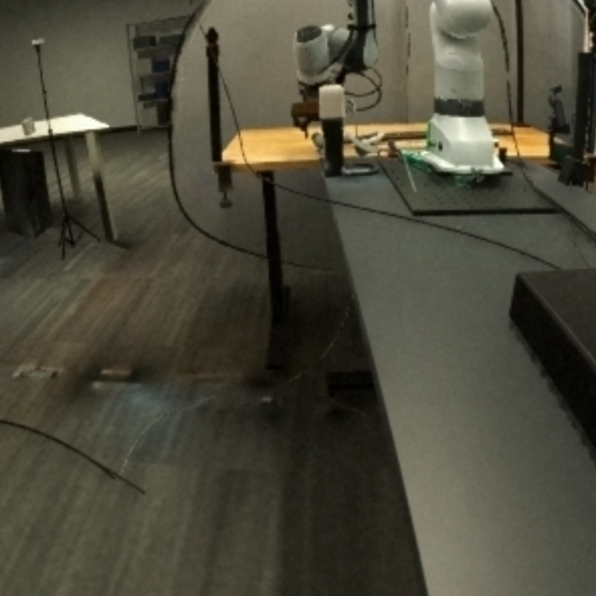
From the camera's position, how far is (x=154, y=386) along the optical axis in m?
1.587

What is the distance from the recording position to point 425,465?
1.082ft

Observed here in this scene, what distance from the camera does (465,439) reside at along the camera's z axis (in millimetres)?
349

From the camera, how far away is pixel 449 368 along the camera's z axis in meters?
0.429

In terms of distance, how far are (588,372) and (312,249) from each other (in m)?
1.944

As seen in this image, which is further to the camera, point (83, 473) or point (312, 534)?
point (83, 473)

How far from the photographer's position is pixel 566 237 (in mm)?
688

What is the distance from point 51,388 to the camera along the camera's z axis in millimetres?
1562

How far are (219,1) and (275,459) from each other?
1.774 metres

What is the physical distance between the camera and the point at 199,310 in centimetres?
204.5

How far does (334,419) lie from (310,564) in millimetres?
508

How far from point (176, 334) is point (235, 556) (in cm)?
104.3

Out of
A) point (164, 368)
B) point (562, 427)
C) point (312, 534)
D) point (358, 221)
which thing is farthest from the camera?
point (164, 368)

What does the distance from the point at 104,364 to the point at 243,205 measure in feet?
3.163

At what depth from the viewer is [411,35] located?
1721mm

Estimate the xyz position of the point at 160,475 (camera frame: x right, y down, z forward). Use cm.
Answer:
(-37.8, 50.5, 123.7)

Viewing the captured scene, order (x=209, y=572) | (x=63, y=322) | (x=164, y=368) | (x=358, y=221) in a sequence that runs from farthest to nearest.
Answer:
1. (x=63, y=322)
2. (x=164, y=368)
3. (x=209, y=572)
4. (x=358, y=221)

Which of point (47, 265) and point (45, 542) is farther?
point (47, 265)

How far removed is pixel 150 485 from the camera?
1.203 m

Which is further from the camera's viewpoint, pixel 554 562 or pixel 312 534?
pixel 312 534

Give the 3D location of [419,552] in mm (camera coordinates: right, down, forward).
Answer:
(76, 162, 265)

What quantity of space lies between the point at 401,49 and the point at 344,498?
168.4 cm

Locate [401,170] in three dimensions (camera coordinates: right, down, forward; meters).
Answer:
(0.237, -0.287, 1.041)
